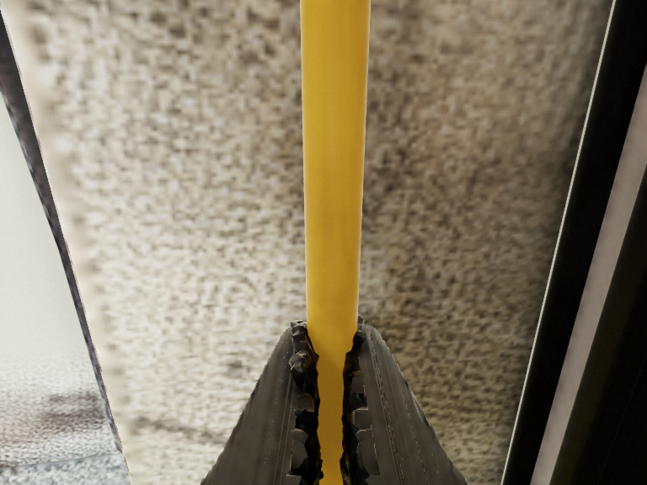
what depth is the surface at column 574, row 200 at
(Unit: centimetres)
I'd estimate 11.2 cm.
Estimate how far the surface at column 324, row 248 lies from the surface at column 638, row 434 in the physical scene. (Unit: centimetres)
Approximately 8.0 cm.
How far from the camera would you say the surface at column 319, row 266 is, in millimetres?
Roughly 86 mm.
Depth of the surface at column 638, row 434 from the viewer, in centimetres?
13.2 cm.
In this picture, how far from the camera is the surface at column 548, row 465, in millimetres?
About 144 mm from the camera.
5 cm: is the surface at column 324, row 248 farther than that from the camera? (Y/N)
Y
